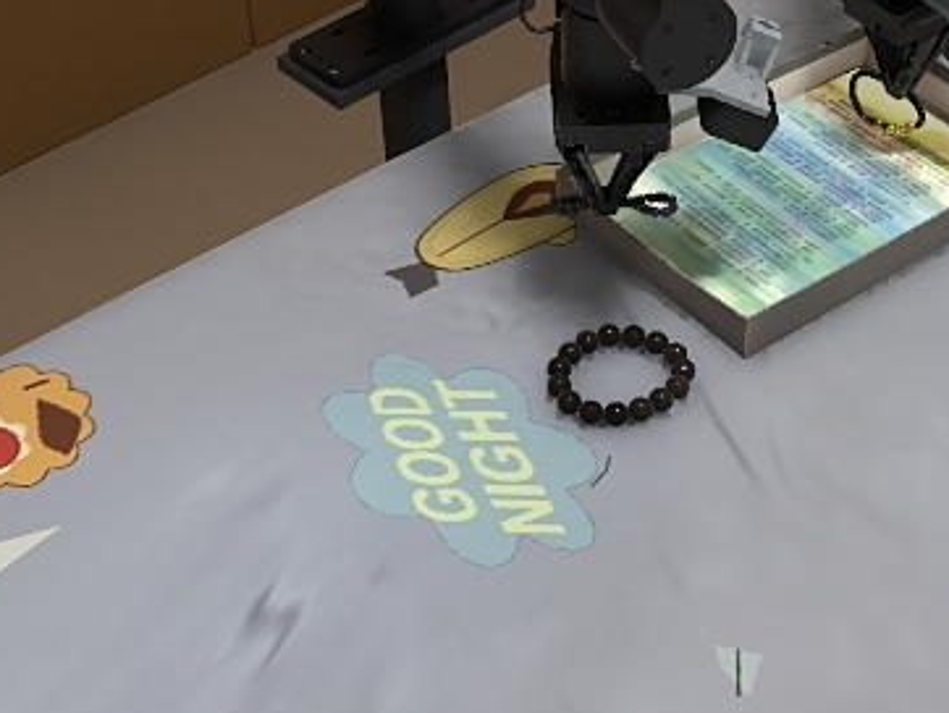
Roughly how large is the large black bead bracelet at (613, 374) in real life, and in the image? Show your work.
Actual size ≈ 8.8 cm
Endpoints: (545, 368), (689, 382)
Apparent size = √((689 - 545)² + (382 - 368)²) = 145 px
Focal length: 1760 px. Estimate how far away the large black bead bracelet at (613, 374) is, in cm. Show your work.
Distance from the camera = focal length · actual size / apparent size = 1760 · 8.8 / 145 = 106.8 cm
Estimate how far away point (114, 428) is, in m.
1.054
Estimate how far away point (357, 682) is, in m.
0.912
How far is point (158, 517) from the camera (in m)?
0.998
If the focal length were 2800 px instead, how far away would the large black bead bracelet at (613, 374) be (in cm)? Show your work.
Distance from the camera = focal length · actual size / apparent size = 2800 · 8.8 / 145 = 169.9 cm
